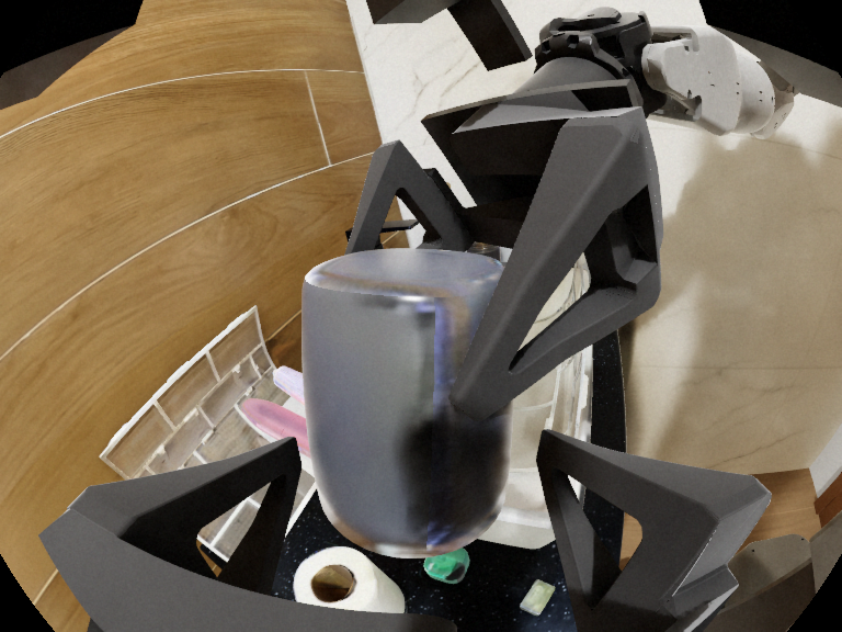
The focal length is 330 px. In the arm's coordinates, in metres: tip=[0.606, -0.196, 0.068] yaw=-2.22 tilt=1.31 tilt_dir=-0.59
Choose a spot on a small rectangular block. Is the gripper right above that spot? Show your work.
Small rectangular block: at (539, 601)
Where the gripper would land: (436, 500)
Gap right in the image ≈ 0.059 m
Gap up in the image ≈ -0.015 m
Image right, in the arm's axes = (cos(yaw), sin(yaw)) = (cos(-2.22), sin(-2.22)) = (-0.605, -0.797)
Image up, in the arm's axes = (-sin(yaw), cos(yaw)) = (0.797, -0.605)
Move = gap right × image right + gap up × image up = 0.059 × (-0.605, -0.797) + (-0.015) × (0.797, -0.605) = (-0.048, -0.038) m
Goal = tip + move = (0.606, -0.196) + (-0.048, -0.038) = (0.558, -0.234) m
Length of the move = √((-0.048)² + (-0.038)²) = 0.061 m
Lined up (within 0.02 m)? 0.061 ≥ 0.02, so no
